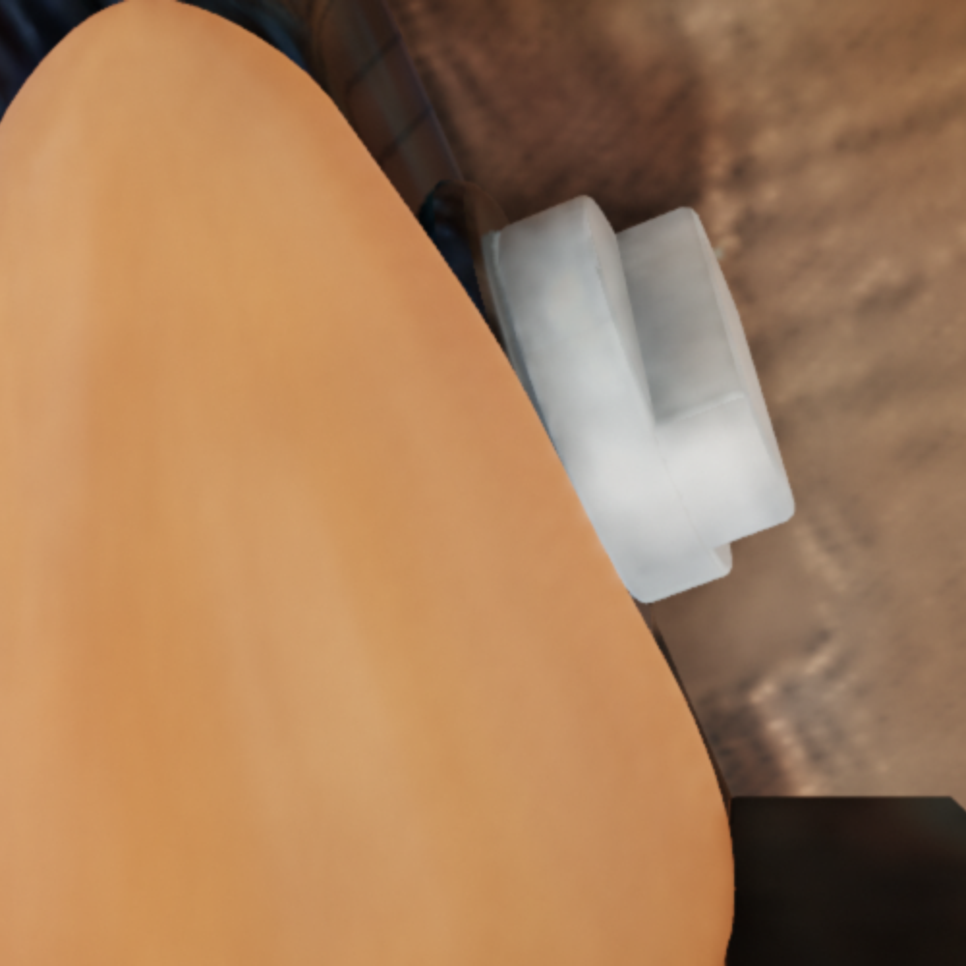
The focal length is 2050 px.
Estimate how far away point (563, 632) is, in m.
0.068
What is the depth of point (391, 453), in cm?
6.5
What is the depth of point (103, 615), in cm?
6.3
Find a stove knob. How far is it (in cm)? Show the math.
Location: (667, 337)
Edges: (579, 197), (719, 577)
Apparent size = √((719 − 579)² + (577 − 197)²) = 405 px
Actual size ≈ 2.6 cm
Distance = focal length × actual size / apparent size = 2050 × 2.6 / 405 = 13.2 cm
